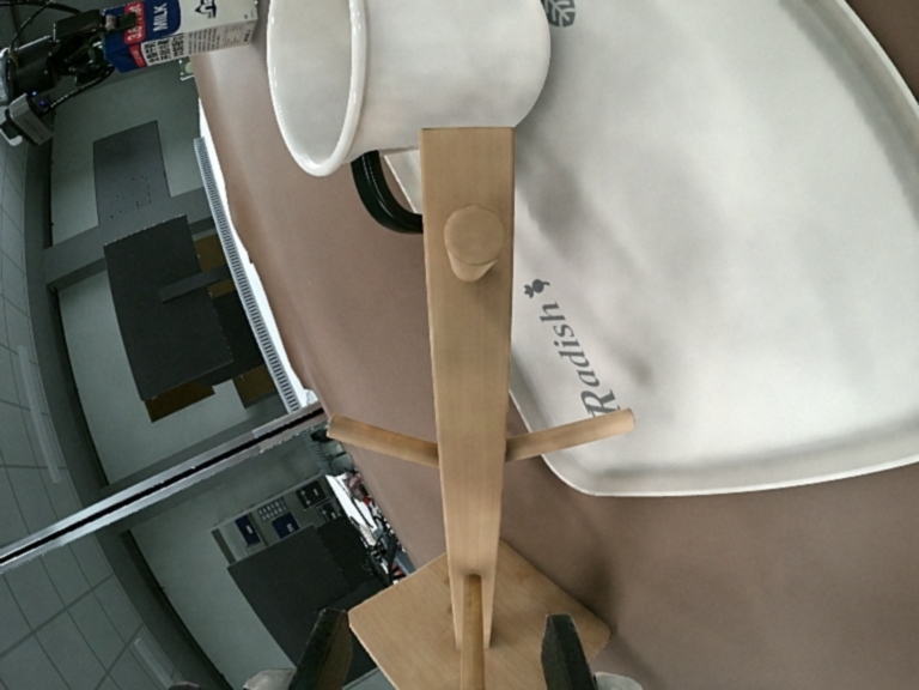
The gripper's vertical error to the spot at pixel (655, 179), expressed in its own frame, is 5.8 in up.
Right now, the wooden cup rack seen at (474, 615) is 2.5 in from the gripper tips.
The spot at pixel (655, 179) is positioned to the gripper's right.
Pointing the fingers straight at the spot at pixel (456, 401) calls for a shift of 0.1 in to the right and 2.7 in up.
The off-center distance of the spot at pixel (597, 337) from the gripper centerline is 2.6 in to the right.
